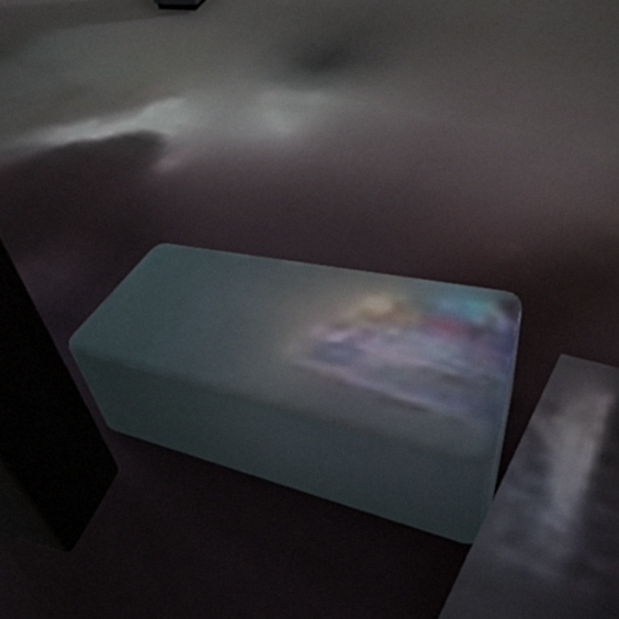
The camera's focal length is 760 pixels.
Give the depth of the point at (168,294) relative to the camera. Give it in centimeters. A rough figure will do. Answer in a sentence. The depth of the point at (168,294) is 34 cm.
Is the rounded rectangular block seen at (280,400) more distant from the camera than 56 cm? no
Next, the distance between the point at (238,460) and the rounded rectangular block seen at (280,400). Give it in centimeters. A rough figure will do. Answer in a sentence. From the point at (238,460) to the rounded rectangular block seen at (280,400) it is 5 cm.
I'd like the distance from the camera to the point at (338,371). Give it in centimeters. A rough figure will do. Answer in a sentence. In camera coordinates, the point at (338,371) has a depth of 29 cm.
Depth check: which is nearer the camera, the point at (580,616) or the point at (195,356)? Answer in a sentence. Of the point at (580,616) and the point at (195,356), the one in front from the camera's view is the point at (580,616).
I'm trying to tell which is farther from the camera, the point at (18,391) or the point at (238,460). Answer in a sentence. Between the point at (18,391) and the point at (238,460), the object deeper in the scene is the point at (238,460).
